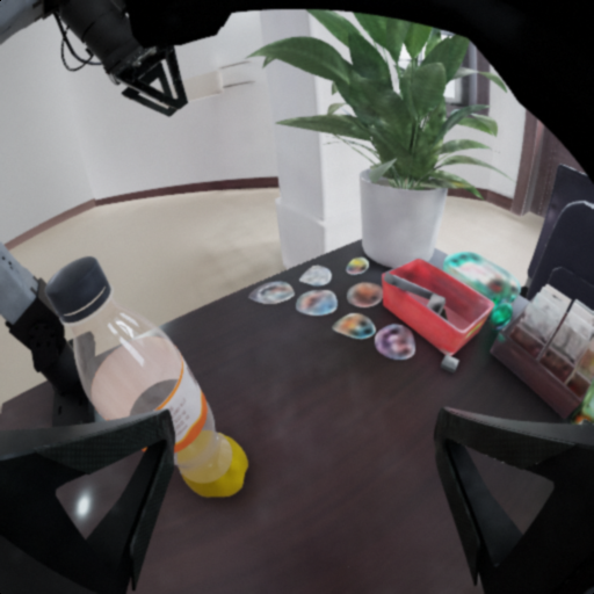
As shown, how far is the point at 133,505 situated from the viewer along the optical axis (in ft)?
0.20

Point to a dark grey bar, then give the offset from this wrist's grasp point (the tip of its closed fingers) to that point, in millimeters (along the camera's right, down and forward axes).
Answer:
(421, 290), offset (167, -55, 279)

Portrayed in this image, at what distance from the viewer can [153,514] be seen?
64 millimetres

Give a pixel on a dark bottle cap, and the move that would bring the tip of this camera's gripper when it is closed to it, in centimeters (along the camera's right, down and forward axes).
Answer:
[67, 292], offset (-9.2, -4.8, -0.1)

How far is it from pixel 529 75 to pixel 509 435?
0.07 metres

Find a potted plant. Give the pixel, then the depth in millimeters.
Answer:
(398,186), 461 millimeters

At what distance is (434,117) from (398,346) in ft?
1.15

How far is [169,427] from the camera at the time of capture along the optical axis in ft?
0.29

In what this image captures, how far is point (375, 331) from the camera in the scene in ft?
1.24

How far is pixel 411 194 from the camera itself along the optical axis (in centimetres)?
38.6

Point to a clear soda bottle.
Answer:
(143, 355)

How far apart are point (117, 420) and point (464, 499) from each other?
0.11 m

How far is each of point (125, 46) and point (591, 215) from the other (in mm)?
914

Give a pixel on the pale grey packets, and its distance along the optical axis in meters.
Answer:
(529, 318), 0.282 meters

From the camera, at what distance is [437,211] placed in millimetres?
413

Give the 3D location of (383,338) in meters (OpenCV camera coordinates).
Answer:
(0.114, 0.054, 0.367)

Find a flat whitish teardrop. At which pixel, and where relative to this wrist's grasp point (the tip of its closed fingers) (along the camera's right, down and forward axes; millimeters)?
(321, 277), offset (40, -78, 397)

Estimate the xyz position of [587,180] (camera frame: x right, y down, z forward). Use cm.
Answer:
(79.7, -32.0, 45.5)

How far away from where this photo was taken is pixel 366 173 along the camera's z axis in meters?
0.49

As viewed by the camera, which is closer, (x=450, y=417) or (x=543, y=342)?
(x=450, y=417)

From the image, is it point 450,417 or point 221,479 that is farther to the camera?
point 221,479

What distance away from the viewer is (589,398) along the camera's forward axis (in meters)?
0.20

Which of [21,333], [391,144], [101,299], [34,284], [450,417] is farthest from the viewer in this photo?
[391,144]
